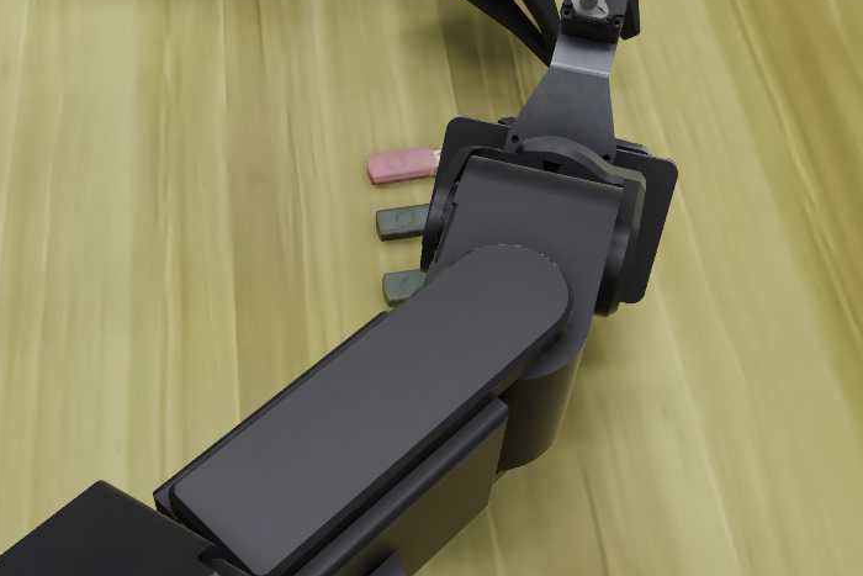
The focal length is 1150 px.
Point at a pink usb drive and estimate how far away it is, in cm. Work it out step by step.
Position in the image: (400, 169)
Edge pixels: (367, 170), (431, 161)
Apparent size = √((431 − 367)² + (170 − 161)²) = 65 px
Actual size ≈ 3.7 cm
Depth = focal length × actual size ÷ apparent size = 1150 × 3.7 ÷ 65 = 65.5 cm
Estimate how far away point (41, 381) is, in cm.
60.3
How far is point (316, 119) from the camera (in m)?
0.689
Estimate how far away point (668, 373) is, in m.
0.582
